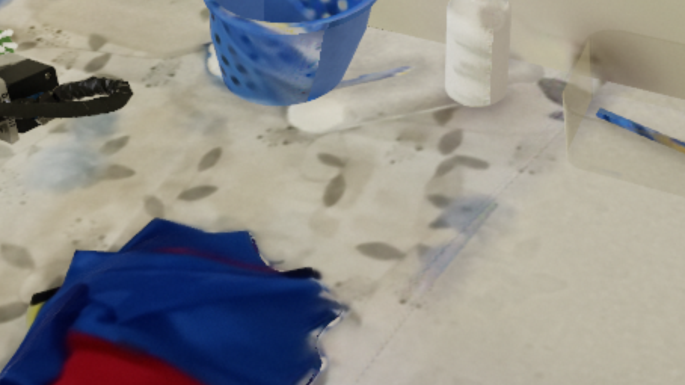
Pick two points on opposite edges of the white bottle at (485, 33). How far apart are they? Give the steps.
Physical span ≈ 4.5 cm
Opposite edges: (446, 33), (509, 34)
Apparent span = √((509 − 446)² + (34 − 33)²) = 63 px
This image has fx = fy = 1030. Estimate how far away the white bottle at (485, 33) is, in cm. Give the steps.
Depth = focal length × physical span / apparent span = 1030 × 4.5 / 63 = 73.6 cm
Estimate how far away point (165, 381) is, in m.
0.55
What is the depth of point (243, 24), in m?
0.72
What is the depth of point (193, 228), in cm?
66.3
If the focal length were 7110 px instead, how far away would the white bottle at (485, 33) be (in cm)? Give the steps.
Depth = focal length × physical span / apparent span = 7110 × 4.5 / 63 = 507.9 cm
